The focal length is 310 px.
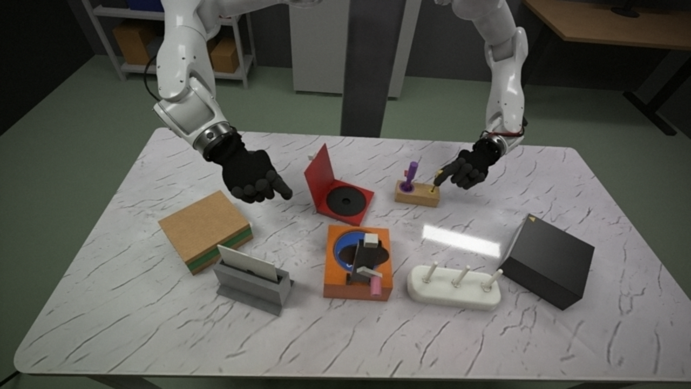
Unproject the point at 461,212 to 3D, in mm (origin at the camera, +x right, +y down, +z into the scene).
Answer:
(360, 56, 967)

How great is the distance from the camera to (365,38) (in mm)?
1064

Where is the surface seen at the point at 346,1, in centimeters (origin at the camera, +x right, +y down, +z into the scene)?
(0.9, -130.5, 211.3)

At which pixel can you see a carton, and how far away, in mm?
(202, 216), 801 mm

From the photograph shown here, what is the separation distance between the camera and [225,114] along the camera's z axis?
2400 millimetres

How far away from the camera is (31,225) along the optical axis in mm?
1641

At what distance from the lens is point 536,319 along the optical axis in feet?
2.492

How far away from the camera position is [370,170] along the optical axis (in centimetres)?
106.0

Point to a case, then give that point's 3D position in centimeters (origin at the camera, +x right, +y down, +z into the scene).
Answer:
(351,209), at (1.7, 4.6, 92.5)

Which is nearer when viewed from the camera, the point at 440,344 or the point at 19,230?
the point at 440,344

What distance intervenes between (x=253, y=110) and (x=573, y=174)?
6.967ft

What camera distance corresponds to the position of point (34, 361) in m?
0.626

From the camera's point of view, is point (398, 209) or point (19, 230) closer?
point (398, 209)

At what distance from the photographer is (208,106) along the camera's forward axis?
22.97 inches

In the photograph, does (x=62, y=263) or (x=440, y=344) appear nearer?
(x=440, y=344)

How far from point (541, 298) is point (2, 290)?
2.147 m

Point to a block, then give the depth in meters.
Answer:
(419, 195), 0.942 meters

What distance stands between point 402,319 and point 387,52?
872mm

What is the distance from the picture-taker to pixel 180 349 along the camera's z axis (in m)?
0.660

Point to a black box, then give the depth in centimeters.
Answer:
[526,258], 77.9 centimeters

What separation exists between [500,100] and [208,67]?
0.794 meters

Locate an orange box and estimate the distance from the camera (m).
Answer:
[343,284], 0.699 m

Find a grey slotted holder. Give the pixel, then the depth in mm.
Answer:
(272, 292), 677 mm
